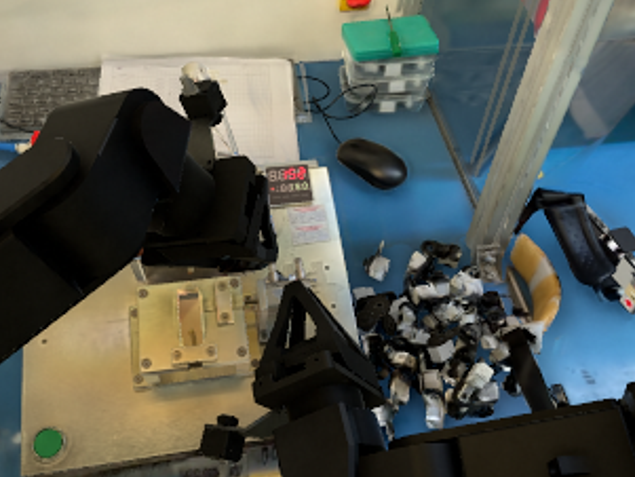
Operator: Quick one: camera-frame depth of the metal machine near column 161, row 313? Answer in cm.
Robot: approximately 63.4 cm
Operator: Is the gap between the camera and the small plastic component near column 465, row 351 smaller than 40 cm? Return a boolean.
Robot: false
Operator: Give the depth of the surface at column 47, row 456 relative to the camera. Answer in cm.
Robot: approximately 63.3 cm
